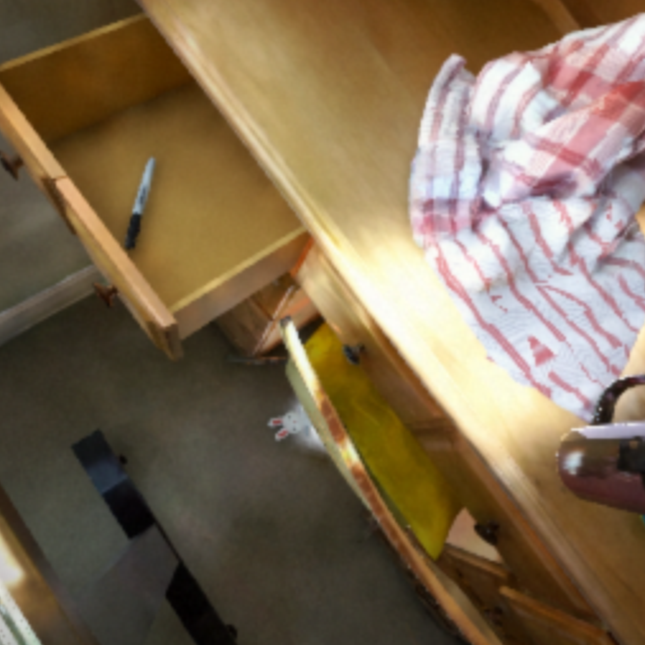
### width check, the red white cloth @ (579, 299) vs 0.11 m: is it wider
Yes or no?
yes

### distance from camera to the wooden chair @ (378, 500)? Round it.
Its depth is about 0.30 m.

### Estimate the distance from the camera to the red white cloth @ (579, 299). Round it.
The camera is 0.42 m from the red white cloth @ (579, 299).

